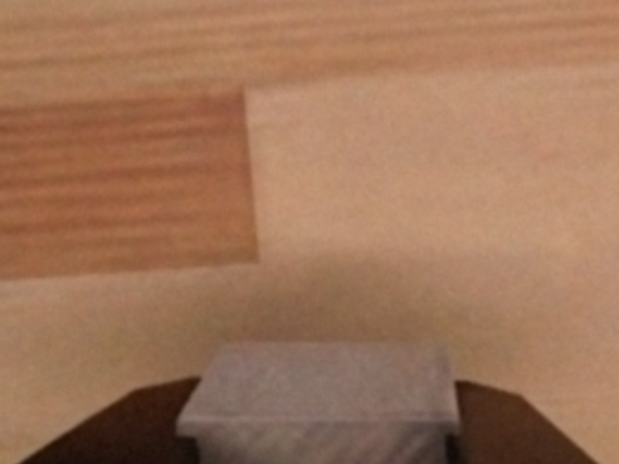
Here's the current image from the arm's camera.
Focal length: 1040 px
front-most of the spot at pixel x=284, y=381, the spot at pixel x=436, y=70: the spot at pixel x=284, y=381
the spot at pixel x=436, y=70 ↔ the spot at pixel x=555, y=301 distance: 5 centimeters
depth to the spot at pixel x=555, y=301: 18 centimeters
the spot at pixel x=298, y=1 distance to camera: 18 centimeters
